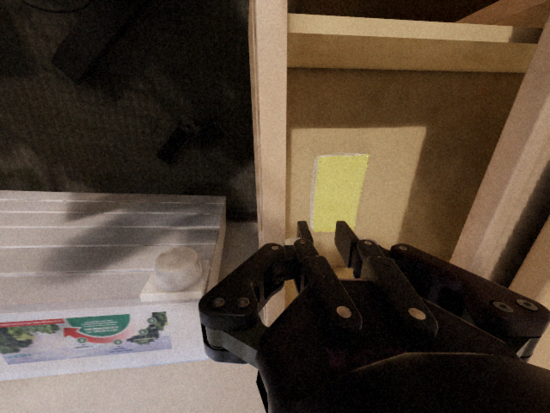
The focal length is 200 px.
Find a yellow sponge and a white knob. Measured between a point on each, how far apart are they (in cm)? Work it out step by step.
Yellow sponge: at (344, 196), depth ~ 29.0 cm
White knob: at (180, 265), depth ~ 27.4 cm
Offset in the image plane ~ 24.9 cm
Depth offset = 29.0 - 27.4 = 1.6 cm
Total distance = sqrt(offset in the image plane**2 + depth offset**2) = sqrt(24.9**2 + 1.6**2) = 25.0 cm
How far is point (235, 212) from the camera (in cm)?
85.1
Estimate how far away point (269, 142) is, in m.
0.152
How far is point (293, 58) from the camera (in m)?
0.206
